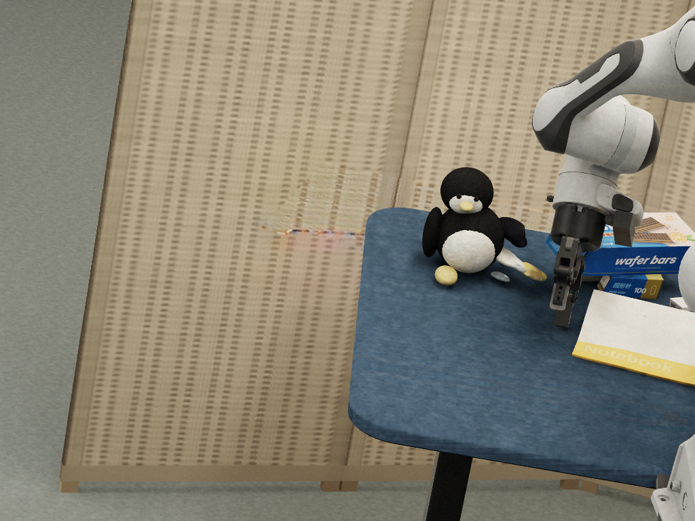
What's the straight distance from pixel (586, 146) over to pixel (527, 454)? Use m. Reply in plain English. 0.49 metres
how far is pixel (459, 520) from pixel (489, 395) in real life
Use m. Reply in plain English. Estimated: 0.36 metres.
What's the camera's distance to pixel (459, 520)? Use m. Reply in plain English. Close to 4.17 metres.
How far off is pixel (641, 340) from pixel (592, 364)? Use m. Reply in plain English. ~0.10 metres
does pixel (442, 317) exceed 2.3 metres in distance from the camera yes
What depth does the camera see pixel (592, 364) at? Use m. Reply in plain English. I'd say 4.01 metres.
What is the depth value of pixel (586, 146)? Use m. Reply in plain English. That's 3.98 metres.
